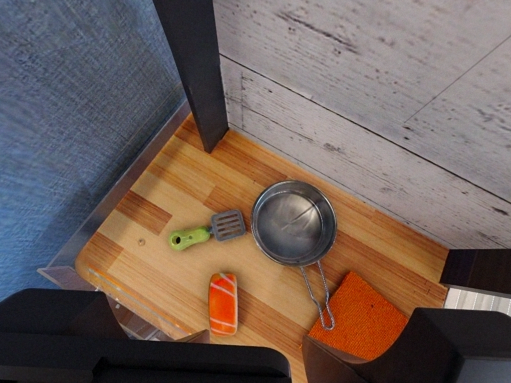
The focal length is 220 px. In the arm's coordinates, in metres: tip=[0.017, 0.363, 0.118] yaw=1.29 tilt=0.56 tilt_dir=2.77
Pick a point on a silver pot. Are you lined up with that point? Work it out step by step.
Silver pot: at (293, 205)
Spot straight below the gripper: (251, 299)
Offset right in the picture ≈ 0.049 m
Offset up in the picture ≈ 0.112 m
Picture right, in the arm's axes = (cos(yaw), sin(yaw)) = (cos(1.29), sin(1.29)) = (0.277, 0.961)
Picture up, in the arm's axes = (-sin(yaw), cos(yaw)) = (-0.961, 0.277)
Move = offset right × picture right + offset up × picture up = 0.049 × (0.277, 0.961) + 0.112 × (-0.961, 0.277) = (-0.094, 0.078) m
New position = tip + move = (0.017, 0.363) + (-0.094, 0.078) = (-0.077, 0.441) m
Distance to move = √((-0.094)² + 0.078²) = 0.122 m
Lined up (within 0.02 m)? 0.122 ≥ 0.02, so no
